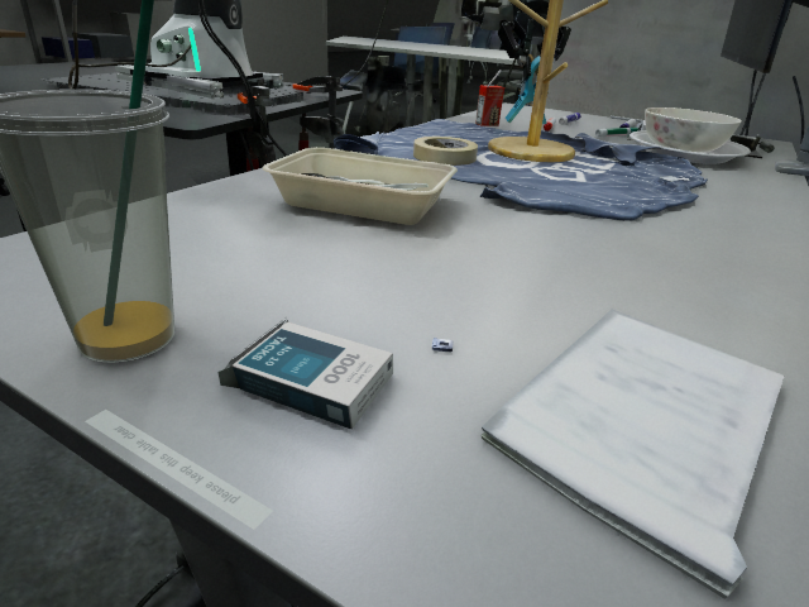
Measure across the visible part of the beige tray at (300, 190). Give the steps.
True size ~ 20.1 cm
Edges: (270, 173), (438, 196)
Apparent size = sqrt((438 - 270)**2 + (196 - 173)**2) = 170 px
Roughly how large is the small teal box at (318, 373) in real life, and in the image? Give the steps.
True size ~ 9.8 cm
Edges: (245, 348), (377, 393)
Apparent size = sqrt((377 - 245)**2 + (393 - 348)**2) = 139 px
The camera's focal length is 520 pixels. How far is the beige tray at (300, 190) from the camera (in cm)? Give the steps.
Depth = focal length * true size / apparent size = 520 * 20.1 / 170 = 61.5 cm
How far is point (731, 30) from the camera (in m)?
1.463
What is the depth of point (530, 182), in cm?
81.7
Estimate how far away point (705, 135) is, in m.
1.001
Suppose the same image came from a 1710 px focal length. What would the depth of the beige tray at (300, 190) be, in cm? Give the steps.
Depth = focal length * true size / apparent size = 1710 * 20.1 / 170 = 202.2 cm
